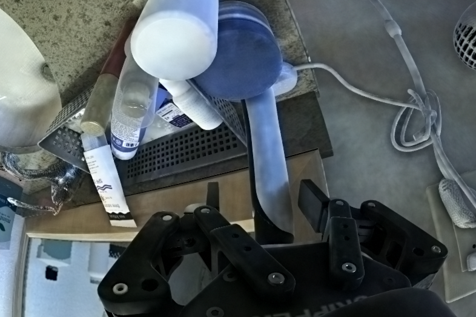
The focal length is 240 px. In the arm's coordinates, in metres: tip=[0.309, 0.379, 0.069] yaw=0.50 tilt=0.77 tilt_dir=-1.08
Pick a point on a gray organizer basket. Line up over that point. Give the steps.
Gray organizer basket: pixel (160, 130)
Where the gripper would land: (246, 80)
Gap right in the image ≈ -0.108 m
Gap up in the image ≈ -0.115 m
Image right, in the arm's axes = (cos(yaw), sin(yaw)) = (cos(0.50), sin(0.50)) = (0.878, 0.479)
Image up, in the arm's axes = (-sin(yaw), cos(yaw)) = (-0.479, 0.878)
Move = gap right · image right + gap up · image up = -0.108 · (0.878, 0.479) + (-0.115) · (-0.479, 0.878) = (-0.040, -0.153) m
New position = tip + move = (0.309, 0.379) + (-0.040, -0.153) = (0.269, 0.226) m
Length of the move = √((-0.040)² + (-0.153)²) = 0.158 m
Lined up already (within 0.02 m)? 0.158 ≥ 0.02, so no
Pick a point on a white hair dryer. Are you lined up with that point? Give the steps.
White hair dryer: pixel (473, 52)
Where the gripper would land: (246, 80)
Gap right in the image ≈ 0.255 m
Gap up in the image ≈ 0.091 m
Image right, in the arm's axes = (cos(yaw), sin(yaw)) = (cos(0.50), sin(0.50)) = (0.878, 0.479)
Image up, in the arm's axes = (-sin(yaw), cos(yaw)) = (-0.479, 0.878)
Move = gap right · image right + gap up · image up = 0.255 · (0.878, 0.479) + 0.091 · (-0.479, 0.878) = (0.180, 0.202) m
New position = tip + move = (0.309, 0.379) + (0.180, 0.202) = (0.489, 0.581) m
Length of the move = √(0.180² + 0.202²) = 0.271 m
Lined up (within 0.02 m)? 0.271 ≥ 0.02, so no
